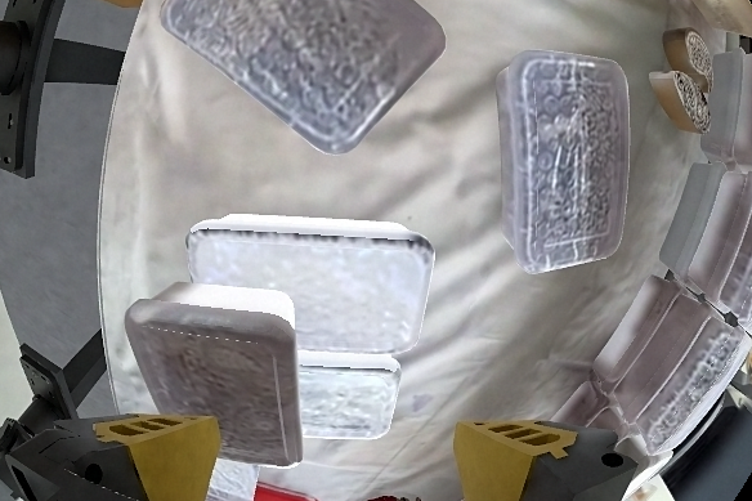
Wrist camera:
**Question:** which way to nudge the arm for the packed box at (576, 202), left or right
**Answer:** Right, no doubt.

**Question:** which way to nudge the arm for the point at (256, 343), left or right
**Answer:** Left, no doubt.

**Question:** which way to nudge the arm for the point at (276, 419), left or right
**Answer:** Left, no doubt.

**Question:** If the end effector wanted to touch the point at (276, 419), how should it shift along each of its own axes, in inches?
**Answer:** The gripper should go 1.4 inches to the left, 0.6 inches down and 1.8 inches forward.

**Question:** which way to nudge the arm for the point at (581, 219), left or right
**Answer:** Right, no doubt.

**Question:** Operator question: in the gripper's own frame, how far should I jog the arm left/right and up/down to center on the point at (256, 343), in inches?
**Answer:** The in-plane displacement from the gripper axis to the point at (256, 343) amounts to 1.4 inches to the left and 1.4 inches up.

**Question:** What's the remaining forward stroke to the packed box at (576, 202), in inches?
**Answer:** Approx. 1.9 inches.

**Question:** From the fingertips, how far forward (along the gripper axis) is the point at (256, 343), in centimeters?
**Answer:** Roughly 2.2 centimeters ahead of the tips.

